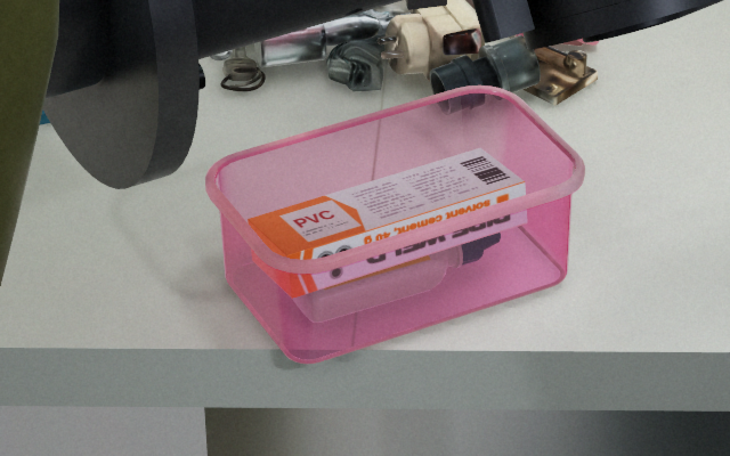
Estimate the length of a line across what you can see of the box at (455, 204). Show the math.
Actual size ≈ 20.2 cm
Endpoints: (224, 272), (585, 167)
Size in pixels = √((585 - 224)² + (272 - 167)²) = 376 px
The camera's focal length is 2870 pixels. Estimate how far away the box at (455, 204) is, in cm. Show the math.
Distance from the camera = focal length · actual size / size in pixels = 2870 · 20.2 / 376 = 154.2 cm
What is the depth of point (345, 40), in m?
1.758
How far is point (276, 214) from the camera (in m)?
1.547
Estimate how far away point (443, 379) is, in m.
1.537
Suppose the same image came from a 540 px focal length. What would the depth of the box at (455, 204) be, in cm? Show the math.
Distance from the camera = focal length · actual size / size in pixels = 540 · 20.2 / 376 = 29.0 cm
